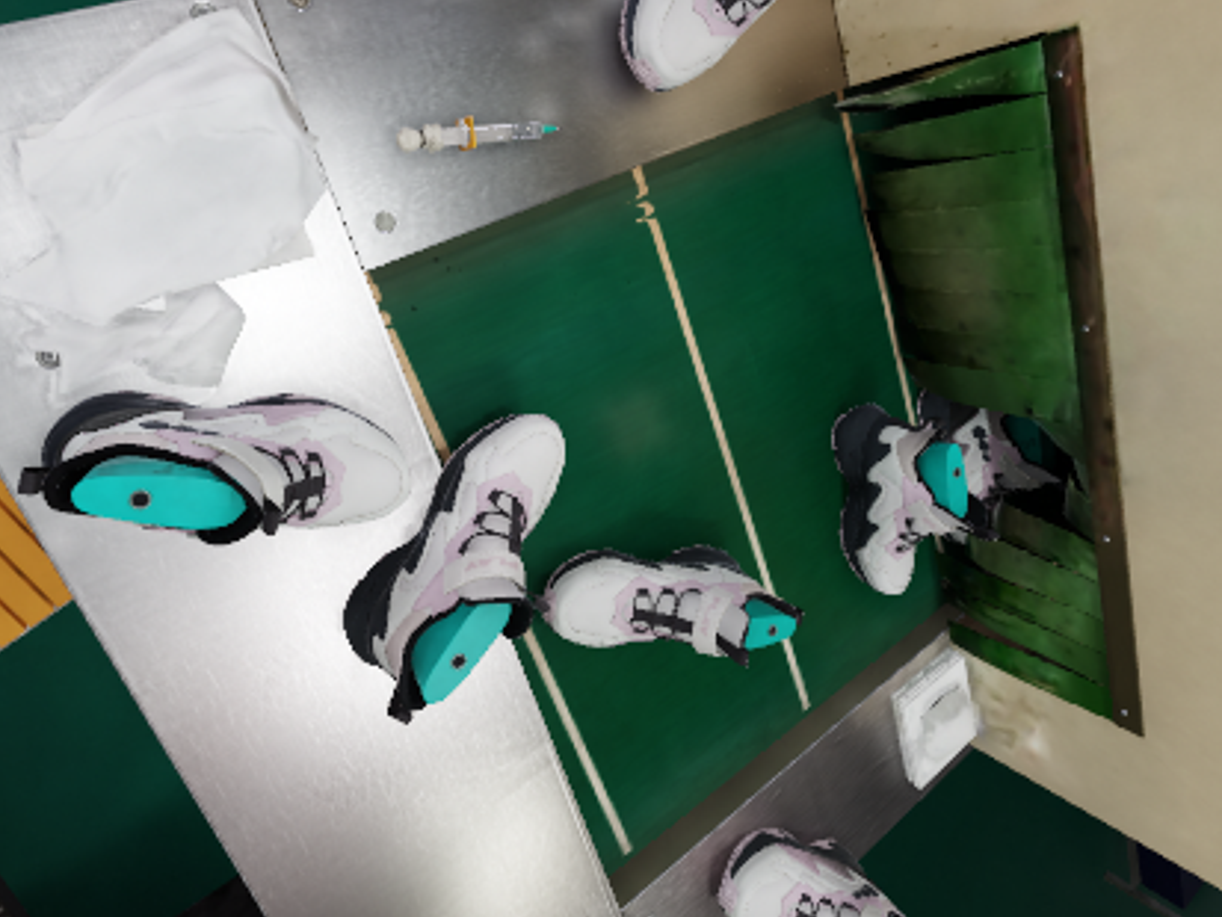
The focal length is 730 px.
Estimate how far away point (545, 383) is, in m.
0.755
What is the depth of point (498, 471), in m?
0.631
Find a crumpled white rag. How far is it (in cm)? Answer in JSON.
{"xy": [208, 329], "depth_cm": 54.5}
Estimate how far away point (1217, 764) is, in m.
0.807
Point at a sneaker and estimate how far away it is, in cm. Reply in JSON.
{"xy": [812, 909], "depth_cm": 87.6}
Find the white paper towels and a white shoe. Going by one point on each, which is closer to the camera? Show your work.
White paper towels: pixel (128, 202), depth ≈ 51.6 cm
White shoe: pixel (631, 601), depth ≈ 75.1 cm
Comparison: 51.6 < 75.1
Answer: white paper towels
